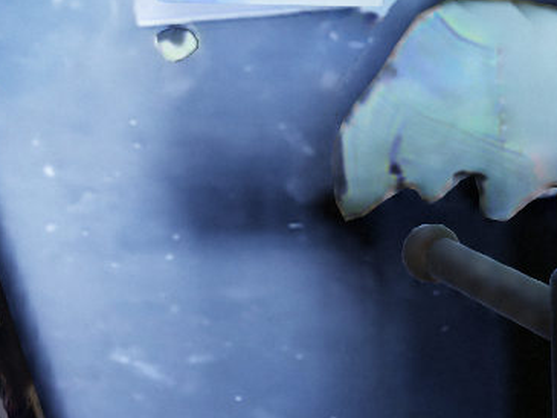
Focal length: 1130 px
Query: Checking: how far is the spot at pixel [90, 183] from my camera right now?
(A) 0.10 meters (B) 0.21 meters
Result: B
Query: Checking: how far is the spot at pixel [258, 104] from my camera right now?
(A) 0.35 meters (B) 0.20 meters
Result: B
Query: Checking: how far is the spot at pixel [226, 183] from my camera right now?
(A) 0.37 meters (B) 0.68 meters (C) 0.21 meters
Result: C
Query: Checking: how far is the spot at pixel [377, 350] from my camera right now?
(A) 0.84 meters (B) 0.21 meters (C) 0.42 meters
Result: B
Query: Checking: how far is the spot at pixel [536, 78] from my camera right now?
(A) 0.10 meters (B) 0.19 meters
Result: B
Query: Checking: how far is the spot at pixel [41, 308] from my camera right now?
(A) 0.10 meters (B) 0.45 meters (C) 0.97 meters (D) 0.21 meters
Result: D
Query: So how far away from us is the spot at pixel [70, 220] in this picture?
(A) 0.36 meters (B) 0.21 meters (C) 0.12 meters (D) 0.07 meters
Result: B
